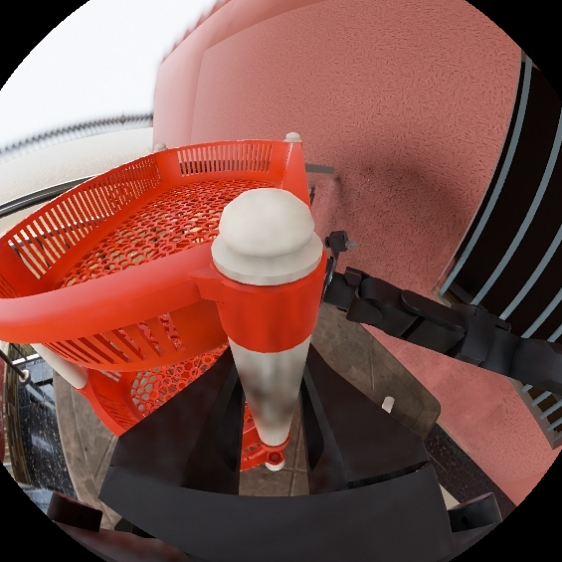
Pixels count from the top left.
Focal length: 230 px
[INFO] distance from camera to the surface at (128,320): 0.038m.
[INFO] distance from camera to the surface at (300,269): 0.040m.
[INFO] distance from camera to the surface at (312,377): 0.067m.
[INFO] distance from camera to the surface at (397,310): 0.325m.
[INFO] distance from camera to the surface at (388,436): 0.038m.
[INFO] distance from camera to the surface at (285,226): 0.037m.
